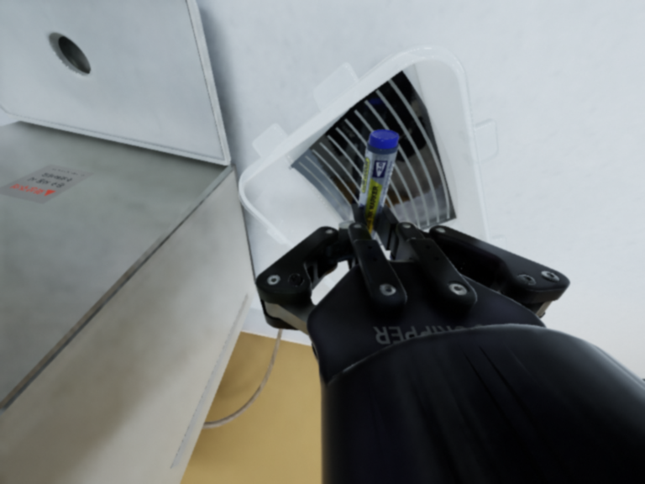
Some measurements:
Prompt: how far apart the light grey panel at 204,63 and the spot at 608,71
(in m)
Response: 0.234 meters

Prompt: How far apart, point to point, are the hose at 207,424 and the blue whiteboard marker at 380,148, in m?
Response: 0.447 meters

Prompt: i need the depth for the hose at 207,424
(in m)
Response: 0.309 meters

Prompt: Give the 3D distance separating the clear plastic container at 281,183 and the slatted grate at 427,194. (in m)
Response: 0.130 meters

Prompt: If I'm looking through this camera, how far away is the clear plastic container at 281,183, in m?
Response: 0.158 meters

